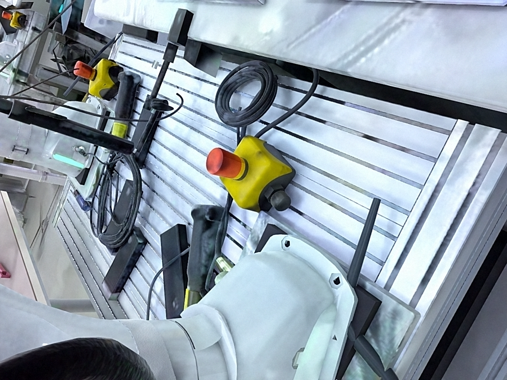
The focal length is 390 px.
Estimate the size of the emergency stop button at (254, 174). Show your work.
Physical size ~ 10.8 cm
Endpoints: (234, 151), (285, 209)
Size in the image = sqrt((285 - 234)**2 + (209 - 151)**2) = 77 px
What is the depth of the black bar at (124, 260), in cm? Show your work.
Physical size ~ 15.9 cm
Endpoints: (106, 296), (141, 230)
Size in the image = sqrt((141 - 106)**2 + (296 - 230)**2) = 75 px
Distance from the camera = focal length * physical size / size in the image = 390 * 15.9 / 75 = 82.7 cm
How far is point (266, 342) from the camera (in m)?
0.358
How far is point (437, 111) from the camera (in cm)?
89.2
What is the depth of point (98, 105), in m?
0.999
